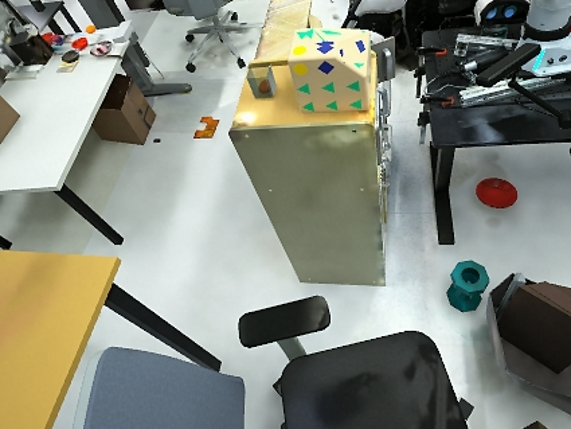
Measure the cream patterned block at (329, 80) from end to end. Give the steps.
Physical size ≈ 20.5 cm
Edges: (329, 28), (329, 112)
Size in the image = 112 − 28 = 84 px
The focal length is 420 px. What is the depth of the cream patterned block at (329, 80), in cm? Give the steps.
Distance = focal length × physical size / size in the image = 420 × 20.5 / 84 = 102.5 cm
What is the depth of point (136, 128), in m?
2.607
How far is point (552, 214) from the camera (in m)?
1.862
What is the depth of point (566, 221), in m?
1.831
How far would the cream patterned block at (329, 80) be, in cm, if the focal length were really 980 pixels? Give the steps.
Distance = focal length × physical size / size in the image = 980 × 20.5 / 84 = 239.2 cm
